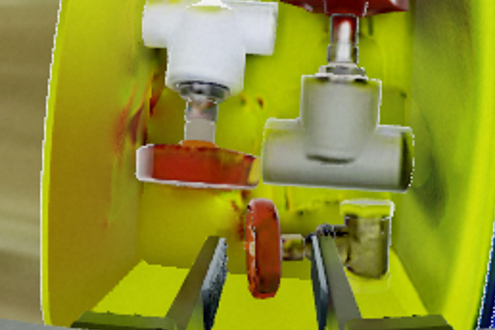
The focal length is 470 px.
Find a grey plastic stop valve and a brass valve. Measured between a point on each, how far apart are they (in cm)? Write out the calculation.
Grey plastic stop valve: at (346, 96), depth ≈ 20.3 cm
Brass valve: at (373, 244), depth ≈ 21.9 cm
Difference in the image plane ≈ 7.1 cm
Depth difference = 21.9 - 20.3 = 1.6 cm
Distance = √(difference in the image plane² + depth difference²) = √(7.1² + 1.6²) = 7.3 cm
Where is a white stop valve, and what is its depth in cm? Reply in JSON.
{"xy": [200, 41], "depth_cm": 20.5}
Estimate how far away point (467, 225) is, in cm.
18.1
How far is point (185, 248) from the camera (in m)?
0.246
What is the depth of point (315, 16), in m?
0.244
